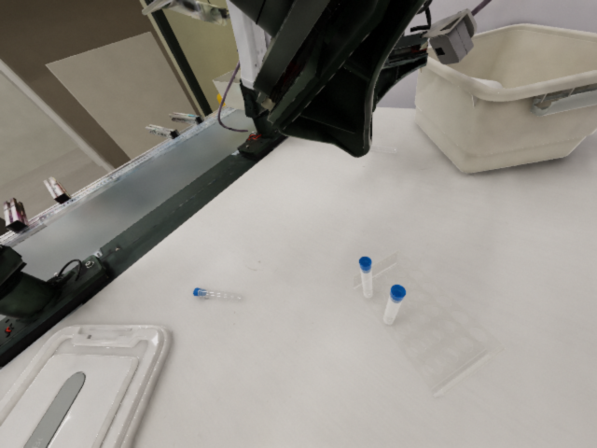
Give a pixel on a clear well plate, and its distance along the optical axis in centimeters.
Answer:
(449,379), 18.6 centimeters

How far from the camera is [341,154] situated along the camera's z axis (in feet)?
1.697

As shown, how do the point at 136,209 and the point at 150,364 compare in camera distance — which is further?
the point at 136,209

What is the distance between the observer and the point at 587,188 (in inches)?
12.49

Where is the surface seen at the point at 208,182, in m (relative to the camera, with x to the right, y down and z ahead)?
(-0.242, -0.111, 0.563)

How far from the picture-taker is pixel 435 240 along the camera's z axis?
0.315m

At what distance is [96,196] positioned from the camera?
659mm

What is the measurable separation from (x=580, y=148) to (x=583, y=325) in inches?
13.62

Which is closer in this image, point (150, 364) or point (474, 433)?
point (474, 433)

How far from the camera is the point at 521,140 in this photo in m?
0.326

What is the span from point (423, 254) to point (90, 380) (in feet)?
1.563

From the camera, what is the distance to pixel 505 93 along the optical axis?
26.7 centimetres

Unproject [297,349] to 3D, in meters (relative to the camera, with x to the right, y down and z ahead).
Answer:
(-0.002, 0.155, 0.259)

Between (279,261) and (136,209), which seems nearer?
(279,261)

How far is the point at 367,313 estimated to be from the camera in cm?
26.9

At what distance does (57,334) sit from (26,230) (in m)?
0.533

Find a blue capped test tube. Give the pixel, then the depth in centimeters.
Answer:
(224, 294), 31.8 centimeters

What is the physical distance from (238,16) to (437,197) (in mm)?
501

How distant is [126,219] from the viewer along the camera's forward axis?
0.535m
